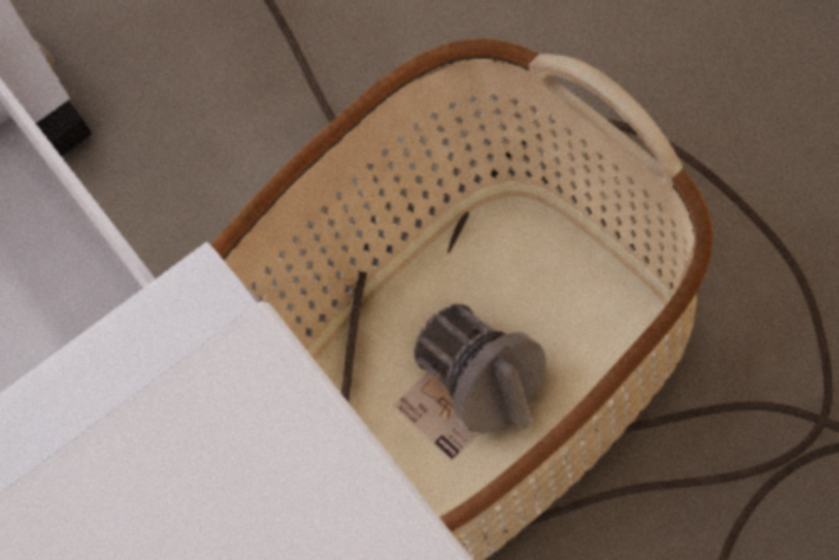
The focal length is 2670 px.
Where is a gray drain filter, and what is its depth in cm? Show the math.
Pixel: (491, 360)
Edges: (415, 343), (532, 398)
Apparent size = sqrt((532 - 415)^2 + (398 - 343)^2) = 129 px
Real size ≈ 7.8 cm
Distance = focal length * real size / apparent size = 2670 * 7.8 / 129 = 161.4 cm
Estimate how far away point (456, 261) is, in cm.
166.3
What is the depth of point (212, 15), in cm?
177.5
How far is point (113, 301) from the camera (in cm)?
83.7
